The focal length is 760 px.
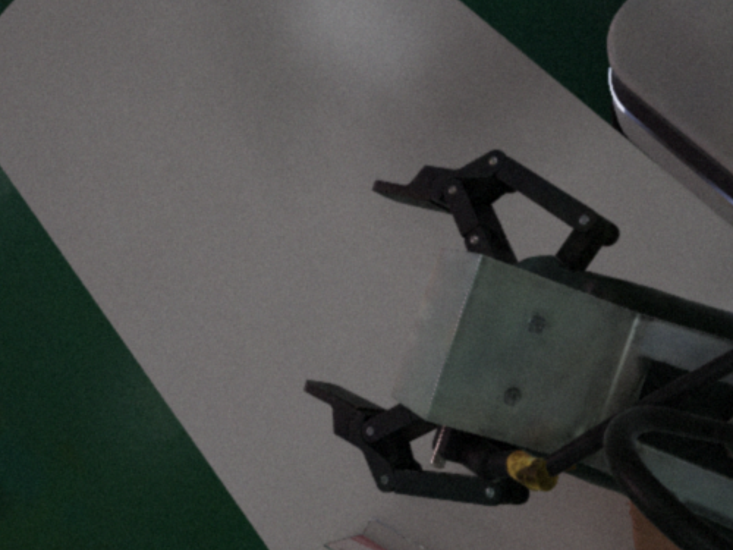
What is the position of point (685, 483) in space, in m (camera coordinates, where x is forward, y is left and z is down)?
(0.191, -0.081, 0.053)

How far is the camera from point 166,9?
3.485 ft

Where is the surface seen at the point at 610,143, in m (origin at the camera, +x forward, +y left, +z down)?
(0.811, -0.262, -0.142)

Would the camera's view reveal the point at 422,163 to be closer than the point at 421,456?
No

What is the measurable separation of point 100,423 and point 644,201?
135.9 cm

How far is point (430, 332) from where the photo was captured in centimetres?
20.3

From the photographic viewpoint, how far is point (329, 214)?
0.91 m

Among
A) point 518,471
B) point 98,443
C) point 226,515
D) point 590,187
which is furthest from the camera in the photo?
point 98,443

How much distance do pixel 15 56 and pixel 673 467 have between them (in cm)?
119.1

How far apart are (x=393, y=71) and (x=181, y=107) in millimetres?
300

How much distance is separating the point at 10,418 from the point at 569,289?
187.8 cm

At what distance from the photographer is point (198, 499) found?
159.8 cm

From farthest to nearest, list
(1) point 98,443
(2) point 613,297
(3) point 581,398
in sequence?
1. (1) point 98,443
2. (2) point 613,297
3. (3) point 581,398

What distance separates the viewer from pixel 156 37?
3.473 feet

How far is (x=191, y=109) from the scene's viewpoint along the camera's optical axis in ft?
3.32

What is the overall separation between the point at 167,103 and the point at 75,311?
946 millimetres

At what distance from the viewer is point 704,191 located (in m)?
1.25

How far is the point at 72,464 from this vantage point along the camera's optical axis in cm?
172.4

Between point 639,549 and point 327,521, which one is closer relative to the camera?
point 639,549

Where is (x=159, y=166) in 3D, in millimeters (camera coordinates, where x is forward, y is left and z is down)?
(1012, 277, -145)

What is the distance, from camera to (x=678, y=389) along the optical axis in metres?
0.17

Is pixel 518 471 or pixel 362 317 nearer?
pixel 518 471

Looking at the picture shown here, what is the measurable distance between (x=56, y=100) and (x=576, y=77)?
0.96 m
